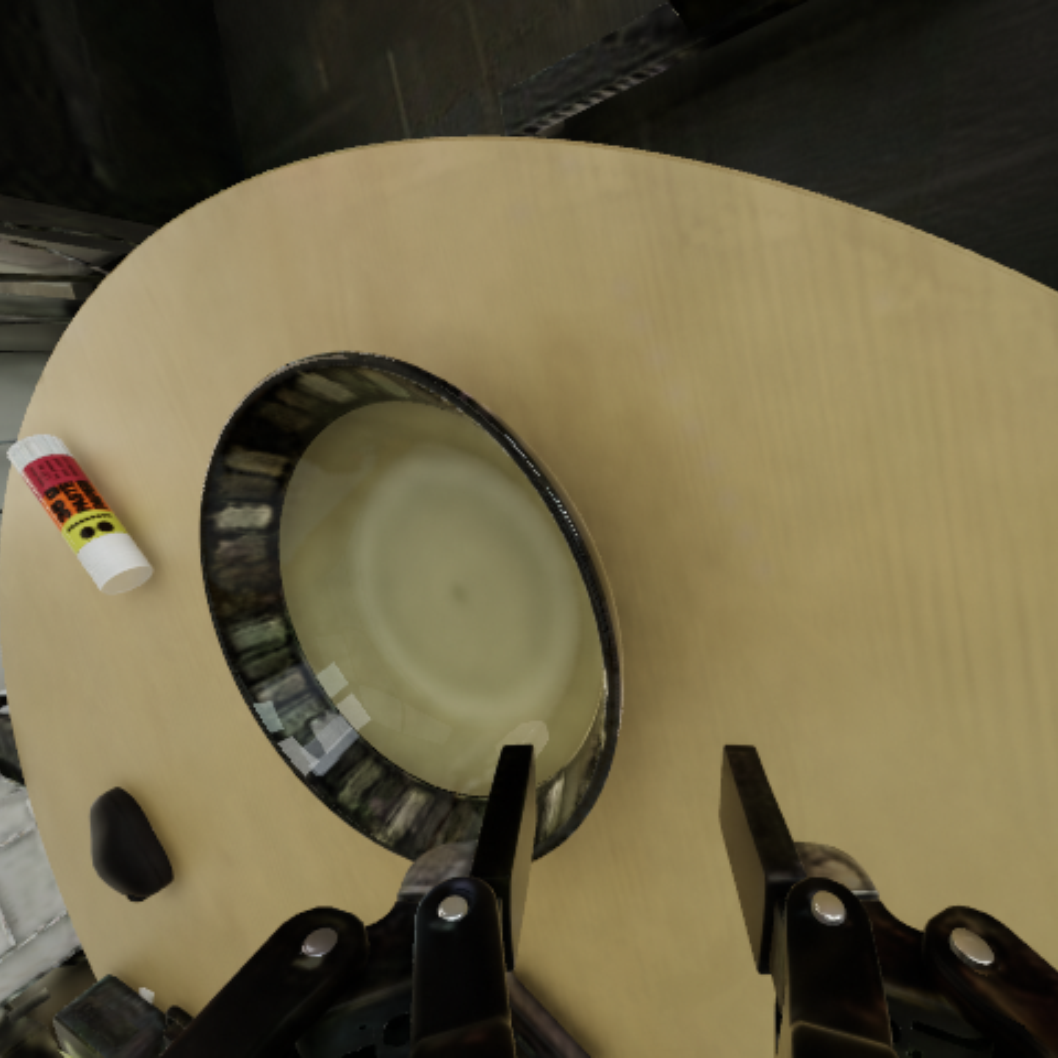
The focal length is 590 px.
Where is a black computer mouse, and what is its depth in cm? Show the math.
Pixel: (117, 862)
Edges: (98, 798), (147, 896)
Size in pixels = sqrt((147 - 98)^2 + (896 - 798)^2) = 110 px
Physical size: about 8.9 cm
Distance from the camera = focal length * physical size / size in pixels = 590 * 8.9 / 110 = 47.7 cm
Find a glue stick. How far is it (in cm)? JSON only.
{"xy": [51, 459], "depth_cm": 38.4}
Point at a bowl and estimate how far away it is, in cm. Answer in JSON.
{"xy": [481, 580], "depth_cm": 25.3}
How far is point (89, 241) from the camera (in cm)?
115.4
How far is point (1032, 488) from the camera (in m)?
0.170
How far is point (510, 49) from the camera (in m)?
0.942
